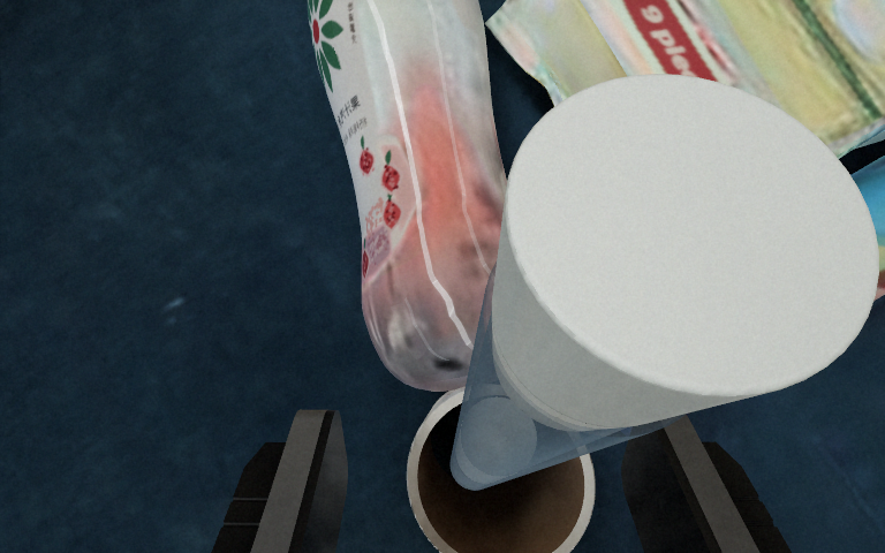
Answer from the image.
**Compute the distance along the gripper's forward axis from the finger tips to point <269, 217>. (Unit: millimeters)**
It's 150 mm.

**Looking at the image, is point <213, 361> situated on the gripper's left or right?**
Looks like left.

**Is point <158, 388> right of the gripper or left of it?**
Left, no doubt.

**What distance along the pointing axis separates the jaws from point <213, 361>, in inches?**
Roughly 4.3 in.

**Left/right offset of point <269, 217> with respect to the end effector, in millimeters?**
It comes to 87 mm left.

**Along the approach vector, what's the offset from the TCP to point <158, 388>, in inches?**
Approx. 4.0 in.

